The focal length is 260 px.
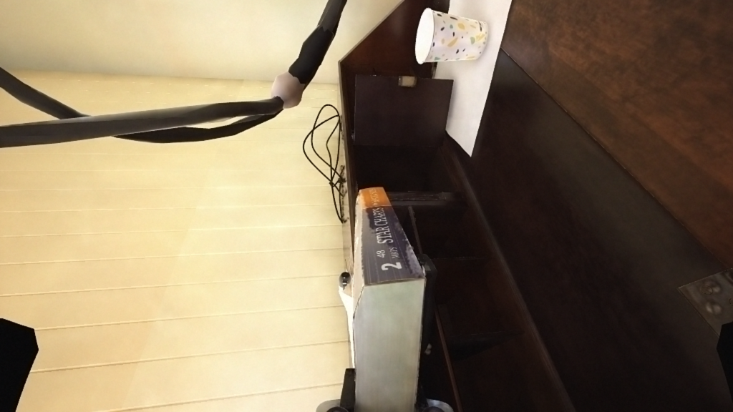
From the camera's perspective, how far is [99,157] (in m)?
0.895

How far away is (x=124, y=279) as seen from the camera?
2.145 feet

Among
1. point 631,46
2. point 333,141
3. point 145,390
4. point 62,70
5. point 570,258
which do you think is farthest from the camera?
point 62,70

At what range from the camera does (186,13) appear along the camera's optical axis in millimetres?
1079

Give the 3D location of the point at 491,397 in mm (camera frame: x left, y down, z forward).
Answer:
(-227, 348, 474)

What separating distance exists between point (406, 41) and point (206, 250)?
87.6cm

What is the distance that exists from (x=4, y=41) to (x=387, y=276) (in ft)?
6.373

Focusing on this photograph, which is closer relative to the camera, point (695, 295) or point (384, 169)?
point (695, 295)

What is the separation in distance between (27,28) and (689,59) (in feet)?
6.395

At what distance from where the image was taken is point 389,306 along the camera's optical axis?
11.3cm

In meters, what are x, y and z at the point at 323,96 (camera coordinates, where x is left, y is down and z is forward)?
(0.210, -0.542, 1.285)

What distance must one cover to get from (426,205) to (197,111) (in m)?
0.489

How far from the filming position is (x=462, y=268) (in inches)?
19.15

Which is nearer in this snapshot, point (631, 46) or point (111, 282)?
point (631, 46)

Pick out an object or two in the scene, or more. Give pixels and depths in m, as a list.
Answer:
- dark cable (331, 183): 0.647 m
- coffee cup (469, 44): 0.469 m
- small open cabinet door (402, 99): 0.595 m

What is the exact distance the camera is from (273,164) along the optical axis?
3.135 feet

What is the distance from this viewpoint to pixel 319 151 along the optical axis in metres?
1.027

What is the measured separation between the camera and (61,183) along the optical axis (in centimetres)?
81.4
